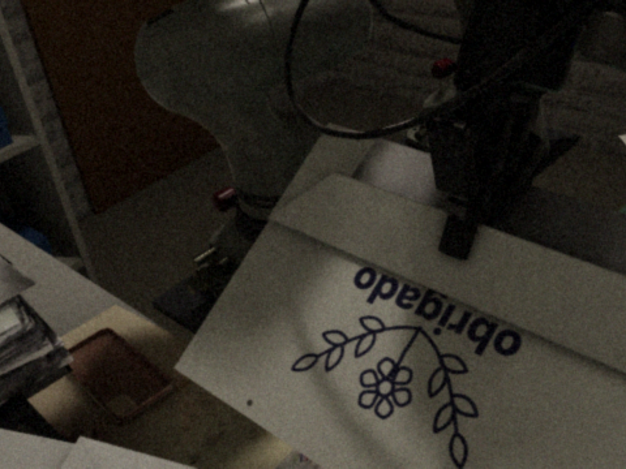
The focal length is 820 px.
Could you estimate how far the pink phone case near (115, 382) is from the camera?
A. 96.8 cm B. 62.2 cm C. 150.5 cm D. 234.1 cm
A
distance camera the spot at (491, 38)
A. 104.2 cm B. 208.3 cm C. 52.1 cm
C
What distance is the spot at (184, 293) from the camera at?
A. 107.6 cm B. 177.6 cm C. 293.0 cm D. 483.5 cm
A
